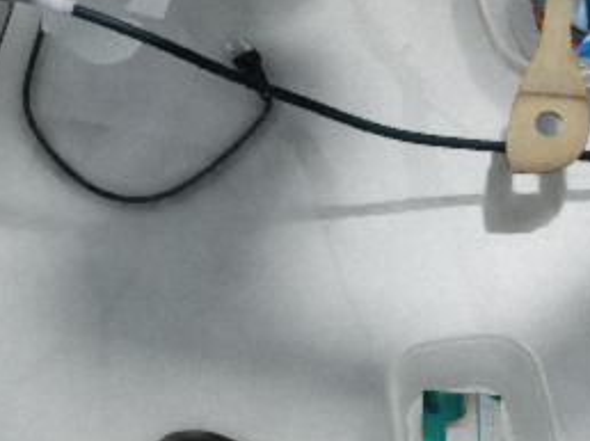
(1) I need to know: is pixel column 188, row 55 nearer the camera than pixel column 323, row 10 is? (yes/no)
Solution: Yes
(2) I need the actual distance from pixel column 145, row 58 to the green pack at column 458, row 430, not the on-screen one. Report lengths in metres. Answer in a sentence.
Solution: The green pack at column 458, row 430 lies at a distance from pixel column 145, row 58 of about 0.4 metres.
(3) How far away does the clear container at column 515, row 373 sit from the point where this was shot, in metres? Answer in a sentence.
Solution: In this image, the depth of the clear container at column 515, row 373 is roughly 1.2 metres.
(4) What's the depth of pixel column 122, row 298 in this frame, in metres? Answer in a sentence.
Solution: The distance from the camera to pixel column 122, row 298 is 1.3 metres.
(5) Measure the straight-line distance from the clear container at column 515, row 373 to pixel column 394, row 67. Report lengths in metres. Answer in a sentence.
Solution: The direct distance between the clear container at column 515, row 373 and pixel column 394, row 67 works out to 0.3 metres.
